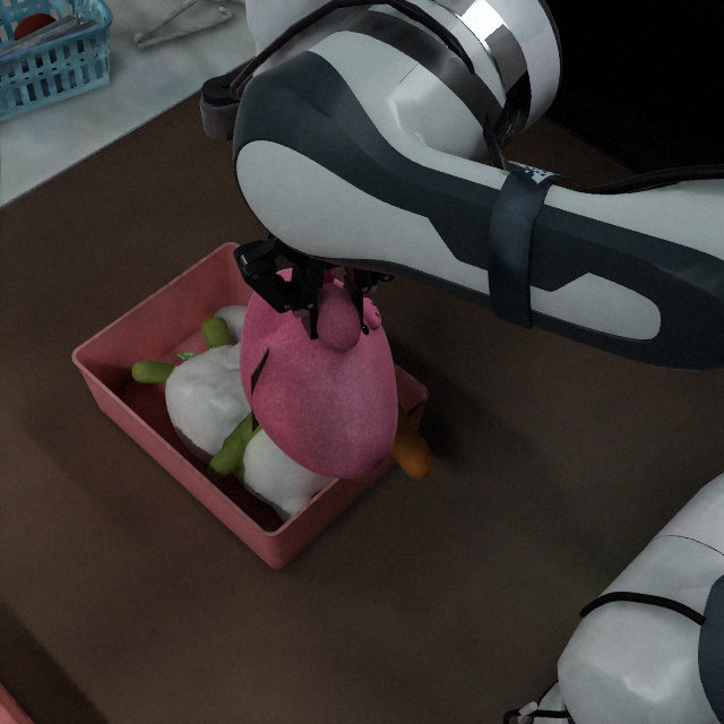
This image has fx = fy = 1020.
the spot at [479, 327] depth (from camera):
1.27 metres
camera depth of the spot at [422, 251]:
0.44 metres
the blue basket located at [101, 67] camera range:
1.55 metres
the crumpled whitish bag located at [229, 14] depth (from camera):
1.63 metres
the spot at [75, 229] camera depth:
1.36 metres
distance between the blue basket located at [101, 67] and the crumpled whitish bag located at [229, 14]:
0.23 metres
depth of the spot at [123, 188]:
1.41 metres
